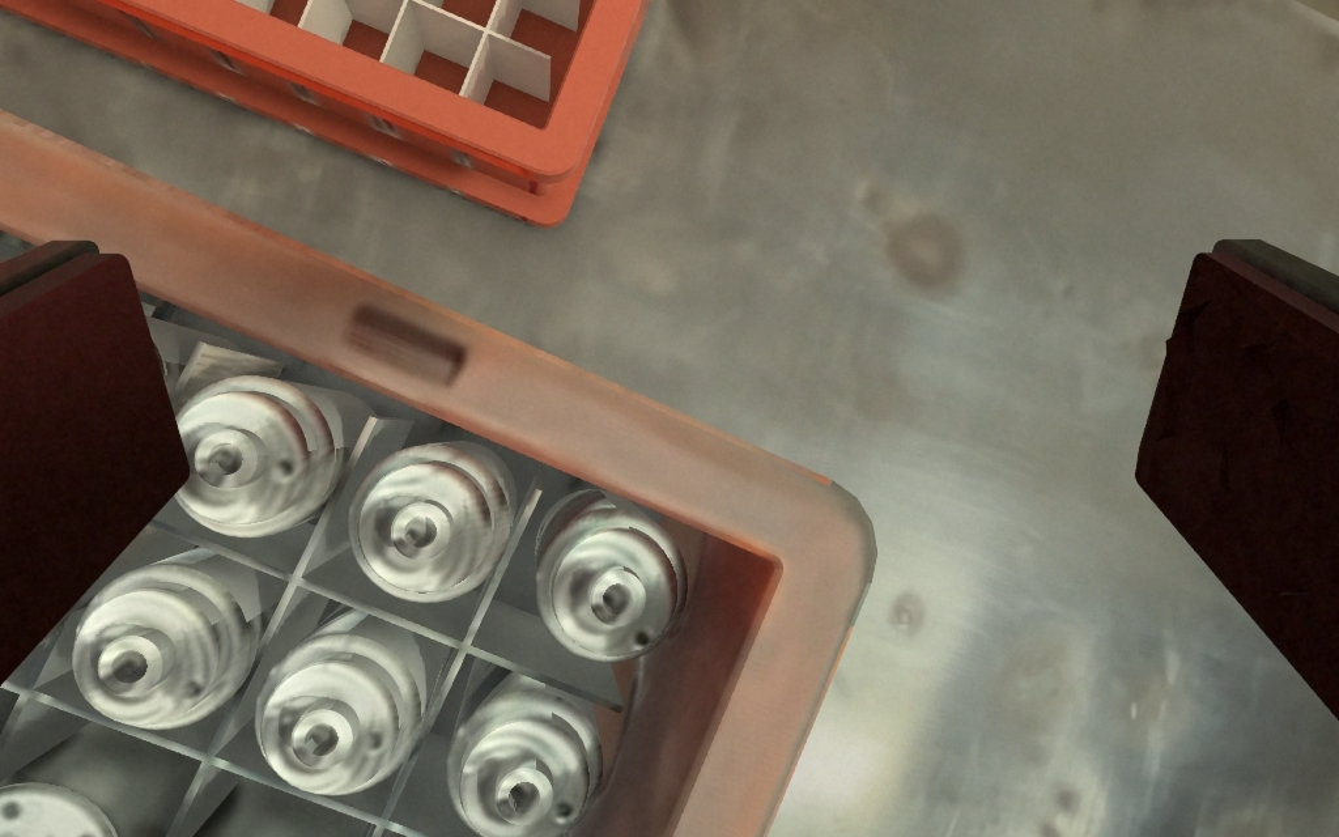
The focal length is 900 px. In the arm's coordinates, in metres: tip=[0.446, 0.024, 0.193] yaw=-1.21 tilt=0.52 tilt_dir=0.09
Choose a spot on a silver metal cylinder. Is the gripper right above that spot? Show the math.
Silver metal cylinder: at (425, 522)
Where the gripper would land: (589, 402)
Offset right in the image ≈ -0.036 m
Offset up in the image ≈ -0.027 m
Image right, in the arm's axes = (cos(yaw), sin(yaw)) = (cos(-1.21), sin(-1.21)) = (0.353, -0.936)
Image up, in the arm's axes = (-sin(yaw), cos(yaw)) = (0.936, 0.353)
Move = offset right * image right + offset up * image up = -0.036 * (0.353, -0.936) + (-0.027) * (0.936, 0.353) = (-0.038, 0.024) m
Target = tip + move = (0.446, 0.024) + (-0.038, 0.024) = (0.408, 0.048) m
Length of the move = sqrt((-0.038)^2 + 0.024^2) = 0.045 m
Lined up (within 0.02 m)? 0.045 >= 0.02, so no
